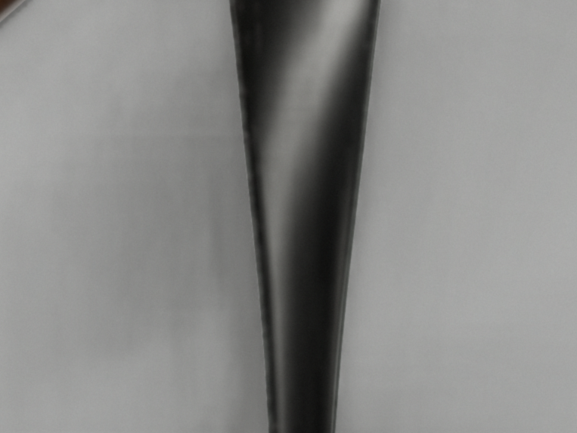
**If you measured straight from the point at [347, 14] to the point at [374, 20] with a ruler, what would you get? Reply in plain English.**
distance from the point at [347, 14] to the point at [374, 20] is roughly 0.3 cm

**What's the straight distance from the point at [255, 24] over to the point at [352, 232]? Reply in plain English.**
Measured in 3D, the distance from the point at [255, 24] to the point at [352, 232] is 2.4 cm.

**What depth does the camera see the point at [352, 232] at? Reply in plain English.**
In camera coordinates, the point at [352, 232] has a depth of 8.0 cm.

